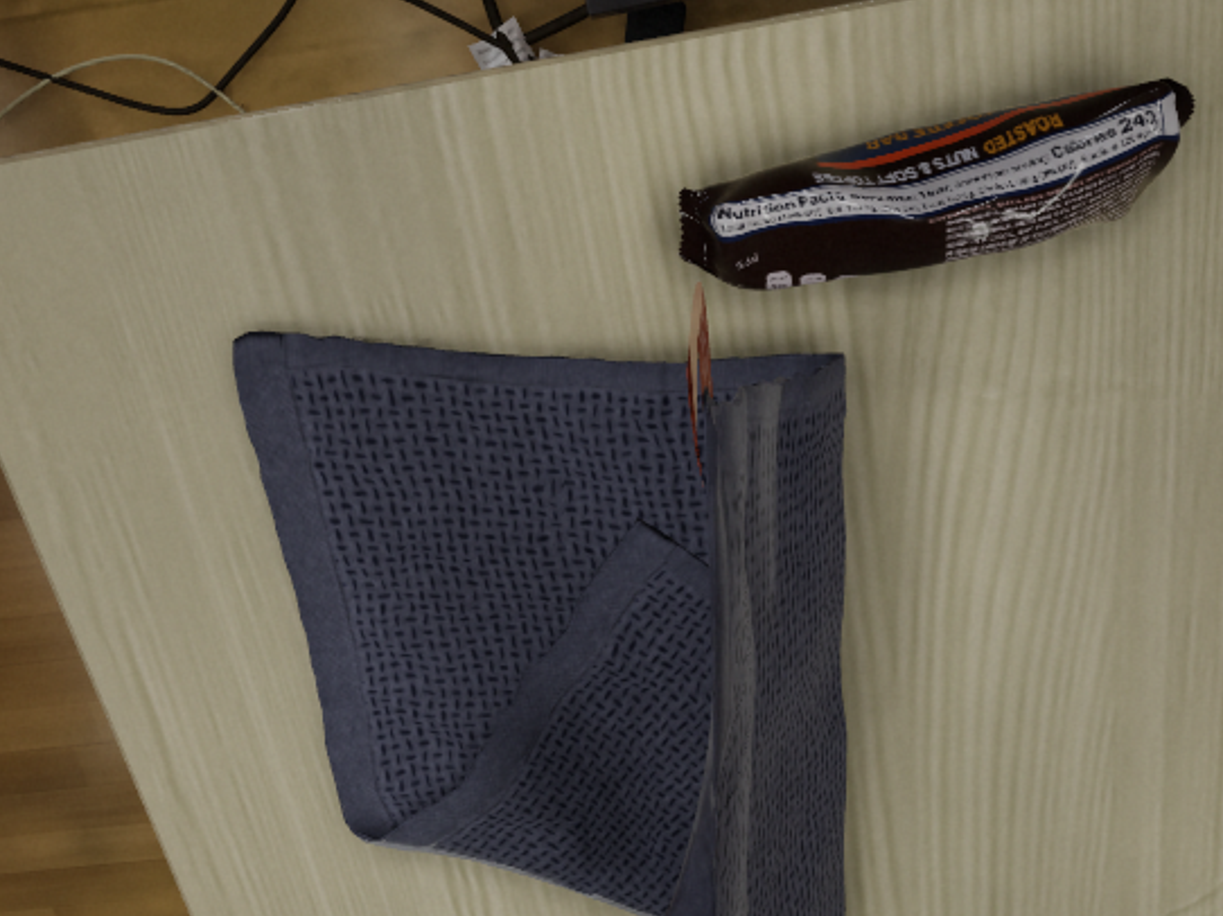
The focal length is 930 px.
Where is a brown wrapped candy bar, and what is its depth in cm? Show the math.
Location: (1057, 170)
Opposite edges: (679, 249), (1179, 142)
Size in the image = sqrt((1179 - 679)^2 + (249 - 142)^2) = 511 px
Physical size: about 12.3 cm
Distance from the camera = focal length * physical size / size in the image = 930 * 12.3 / 511 = 22.4 cm
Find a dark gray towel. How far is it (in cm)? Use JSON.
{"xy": [660, 734], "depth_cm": 30.5}
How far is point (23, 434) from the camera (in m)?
0.28
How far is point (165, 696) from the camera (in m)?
0.31
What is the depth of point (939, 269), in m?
0.26
